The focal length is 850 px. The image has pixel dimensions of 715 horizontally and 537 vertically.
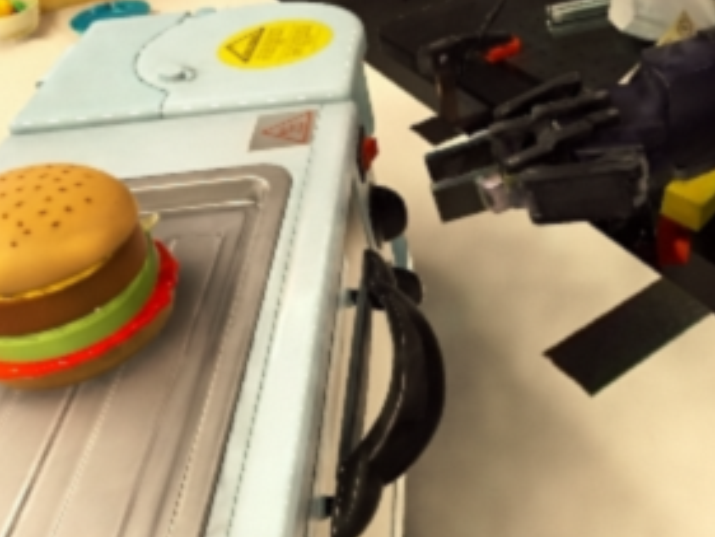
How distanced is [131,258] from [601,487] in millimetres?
284

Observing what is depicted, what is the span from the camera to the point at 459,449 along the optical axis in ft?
1.651

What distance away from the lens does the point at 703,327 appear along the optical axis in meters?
0.531

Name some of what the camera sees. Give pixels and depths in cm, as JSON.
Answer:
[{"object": "hamburger toy", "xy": [47, 265], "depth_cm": 29.4}, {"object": "light blue appliance", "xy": [268, 100], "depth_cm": 44.3}]

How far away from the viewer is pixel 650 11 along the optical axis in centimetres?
73.3

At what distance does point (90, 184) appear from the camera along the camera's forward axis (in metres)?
0.313

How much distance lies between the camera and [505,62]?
83.7cm

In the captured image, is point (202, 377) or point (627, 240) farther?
point (627, 240)

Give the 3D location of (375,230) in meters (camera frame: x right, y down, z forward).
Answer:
(0.010, -0.020, 0.443)

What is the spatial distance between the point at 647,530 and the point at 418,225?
32.4 cm

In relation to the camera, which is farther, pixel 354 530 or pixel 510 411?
pixel 510 411

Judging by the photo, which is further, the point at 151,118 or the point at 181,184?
the point at 151,118

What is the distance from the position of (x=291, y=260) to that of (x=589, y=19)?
0.630 meters

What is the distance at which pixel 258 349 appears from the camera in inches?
11.98

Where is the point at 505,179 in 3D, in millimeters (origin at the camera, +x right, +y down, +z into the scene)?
(73, -44, 410)

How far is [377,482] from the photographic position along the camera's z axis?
0.275 metres

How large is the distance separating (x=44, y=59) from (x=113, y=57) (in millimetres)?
647

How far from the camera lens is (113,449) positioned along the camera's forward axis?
0.294m
